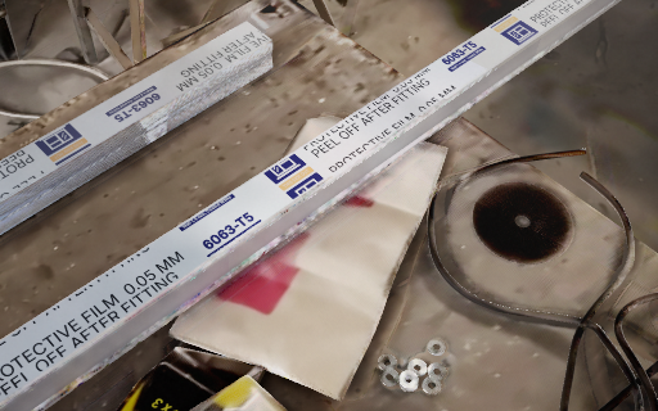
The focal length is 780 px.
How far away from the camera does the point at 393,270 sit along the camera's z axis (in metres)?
0.759

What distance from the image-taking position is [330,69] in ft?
3.092

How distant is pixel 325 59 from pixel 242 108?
0.128 metres

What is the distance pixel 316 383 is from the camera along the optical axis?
0.683 m

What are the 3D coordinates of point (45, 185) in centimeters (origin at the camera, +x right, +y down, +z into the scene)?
(-28.5, -2.0, 78.2)

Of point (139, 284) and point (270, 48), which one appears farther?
point (270, 48)

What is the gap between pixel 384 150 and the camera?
0.818m

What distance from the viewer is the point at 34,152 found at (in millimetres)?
790

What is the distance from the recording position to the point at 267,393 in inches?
26.53

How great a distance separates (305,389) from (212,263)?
140mm

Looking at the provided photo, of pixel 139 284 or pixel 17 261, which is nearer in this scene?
pixel 139 284

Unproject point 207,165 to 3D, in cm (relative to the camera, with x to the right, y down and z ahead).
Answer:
(-13.3, -4.4, 85.0)

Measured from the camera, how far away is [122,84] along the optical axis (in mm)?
922

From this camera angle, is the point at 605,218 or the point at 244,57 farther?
the point at 244,57

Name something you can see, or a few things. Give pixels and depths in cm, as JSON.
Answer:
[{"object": "long aluminum profile", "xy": [86, 343], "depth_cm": 63.1}, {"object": "dark disc", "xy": [546, 221], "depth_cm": 81.1}, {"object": "beige paper packet", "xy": [327, 306], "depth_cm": 73.2}]

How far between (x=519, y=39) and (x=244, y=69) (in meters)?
0.327

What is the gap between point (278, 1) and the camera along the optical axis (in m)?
1.017

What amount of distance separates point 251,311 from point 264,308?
0.040 ft
